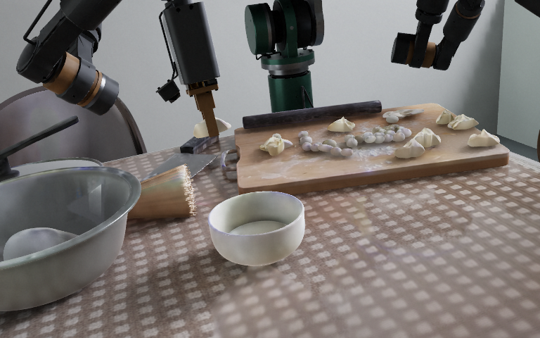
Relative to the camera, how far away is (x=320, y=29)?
1.11 metres

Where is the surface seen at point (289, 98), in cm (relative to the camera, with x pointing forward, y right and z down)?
(115.4, 4.4, -15.9)

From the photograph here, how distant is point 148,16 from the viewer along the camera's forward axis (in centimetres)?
210.5

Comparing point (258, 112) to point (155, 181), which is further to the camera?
point (258, 112)

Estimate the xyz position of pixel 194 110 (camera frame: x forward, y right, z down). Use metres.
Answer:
(2.296, -0.341, -0.262)

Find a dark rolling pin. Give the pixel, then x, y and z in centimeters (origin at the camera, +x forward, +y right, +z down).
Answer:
(259, 122), at (95.4, -2.0, -8.6)

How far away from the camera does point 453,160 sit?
0.72m

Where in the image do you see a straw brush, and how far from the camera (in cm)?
(174, 183), 67.9 cm

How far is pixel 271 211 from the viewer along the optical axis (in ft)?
2.03

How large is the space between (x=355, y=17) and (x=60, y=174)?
78.10 inches

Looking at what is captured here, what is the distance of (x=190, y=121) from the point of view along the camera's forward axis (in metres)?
2.31

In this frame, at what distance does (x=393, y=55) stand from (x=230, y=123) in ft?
3.89

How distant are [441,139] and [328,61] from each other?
168.6 cm

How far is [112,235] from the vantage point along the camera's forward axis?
1.808 ft

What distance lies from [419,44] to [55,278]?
104.9cm

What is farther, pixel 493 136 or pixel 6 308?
pixel 493 136

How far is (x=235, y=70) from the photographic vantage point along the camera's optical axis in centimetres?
229.7

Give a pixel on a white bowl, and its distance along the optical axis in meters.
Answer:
[232, 221], 0.611 meters

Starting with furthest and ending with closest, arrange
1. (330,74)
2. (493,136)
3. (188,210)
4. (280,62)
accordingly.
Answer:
(330,74) > (280,62) > (493,136) > (188,210)

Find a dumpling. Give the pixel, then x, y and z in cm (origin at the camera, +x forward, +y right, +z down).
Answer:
(413, 145), at (74.2, 20.9, -3.4)

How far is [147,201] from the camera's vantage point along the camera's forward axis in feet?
2.23
